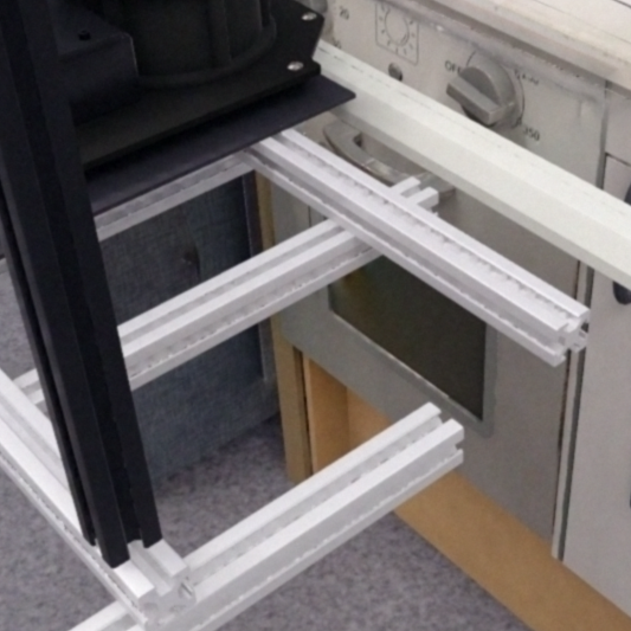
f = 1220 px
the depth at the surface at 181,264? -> 116.9 cm
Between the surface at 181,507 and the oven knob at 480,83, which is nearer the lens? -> the oven knob at 480,83
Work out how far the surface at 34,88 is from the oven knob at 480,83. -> 48.4 cm
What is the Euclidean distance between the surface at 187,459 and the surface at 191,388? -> 9.4 cm
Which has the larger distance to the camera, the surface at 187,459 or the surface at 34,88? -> the surface at 187,459
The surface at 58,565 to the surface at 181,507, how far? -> 13.7 cm
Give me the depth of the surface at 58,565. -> 122.8 cm
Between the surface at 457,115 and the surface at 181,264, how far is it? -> 59.9 cm
